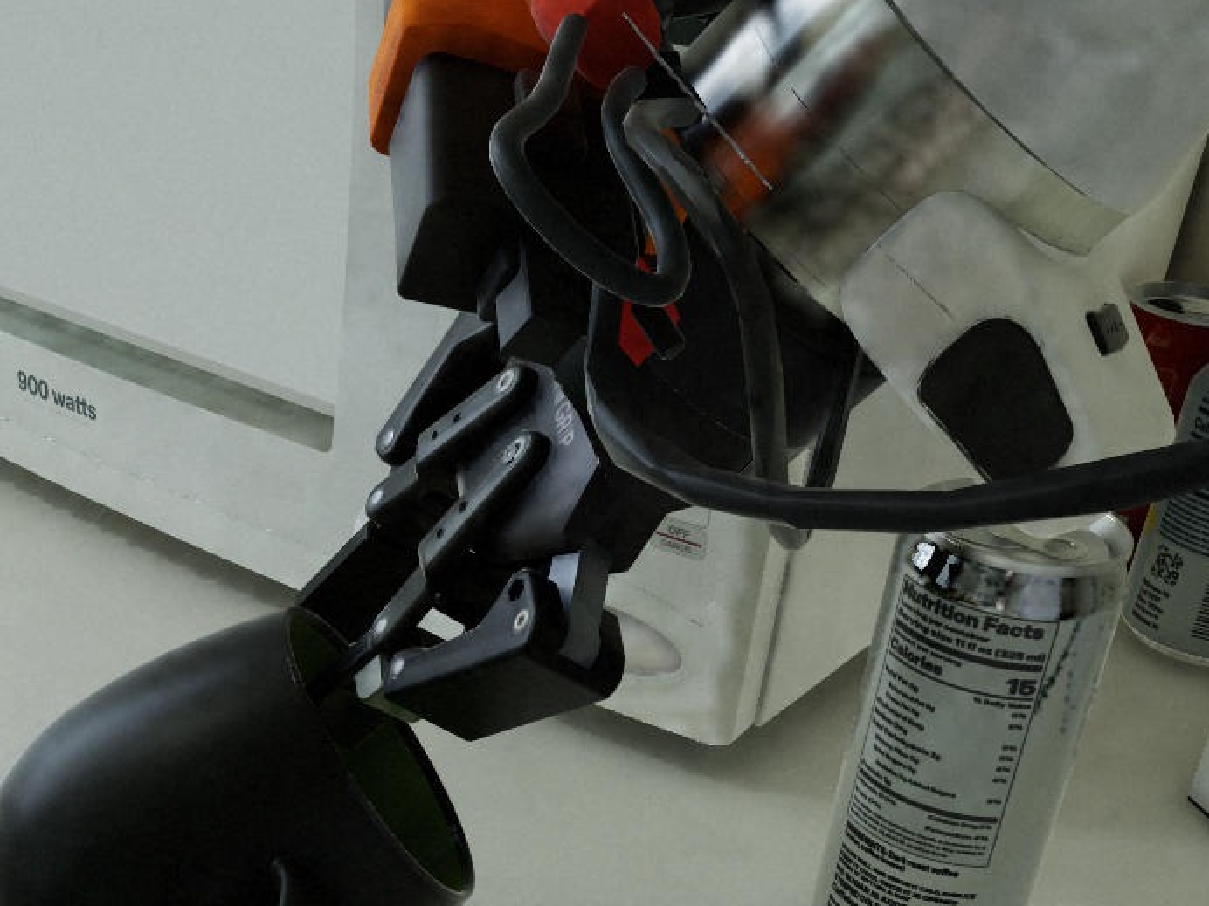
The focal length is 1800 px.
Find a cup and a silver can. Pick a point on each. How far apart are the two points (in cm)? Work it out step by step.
Cup: at (179, 882), depth ≈ 41.9 cm
Silver can: at (1035, 629), depth ≈ 43.4 cm
Gap across the image ≈ 21.4 cm
Depth gap = 43.4 - 41.9 = 1.5 cm
Distance = √(gap across the image² + depth gap²) = √(21.4² + 1.5²) = 21.5 cm
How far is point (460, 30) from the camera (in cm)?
32.1
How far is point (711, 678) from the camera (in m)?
0.609
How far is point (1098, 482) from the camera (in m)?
0.211
